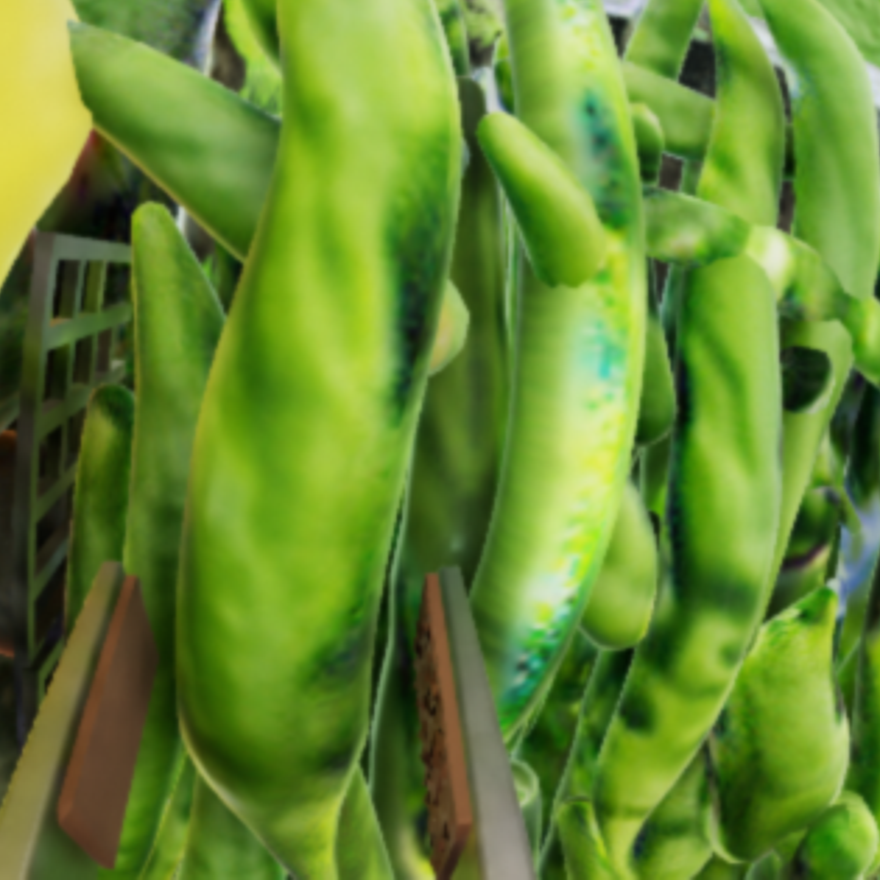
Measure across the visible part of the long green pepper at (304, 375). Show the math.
Real size ≈ 3.3 cm
Edge pixels: (212, 360), (424, 396)
Size in the image = √((424 - 212)² + (396 - 360)²) = 215 px
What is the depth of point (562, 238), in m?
0.108
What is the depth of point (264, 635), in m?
0.099
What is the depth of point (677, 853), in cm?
13.2
